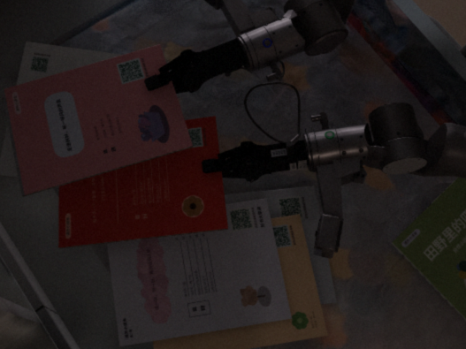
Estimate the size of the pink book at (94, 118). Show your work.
True size ≈ 23.9 cm
Edge pixels: (14, 142), (176, 95)
Apparent size = √((176 - 14)² + (142 - 95)²) = 169 px
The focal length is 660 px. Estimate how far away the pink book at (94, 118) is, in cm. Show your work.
Depth = focal length × true size / apparent size = 660 × 23.9 / 169 = 93.3 cm
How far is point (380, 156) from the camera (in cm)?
87.5
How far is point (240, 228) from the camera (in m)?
0.95
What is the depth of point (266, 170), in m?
0.93
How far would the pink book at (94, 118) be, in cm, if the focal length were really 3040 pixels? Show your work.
Depth = focal length × true size / apparent size = 3040 × 23.9 / 169 = 429.9 cm
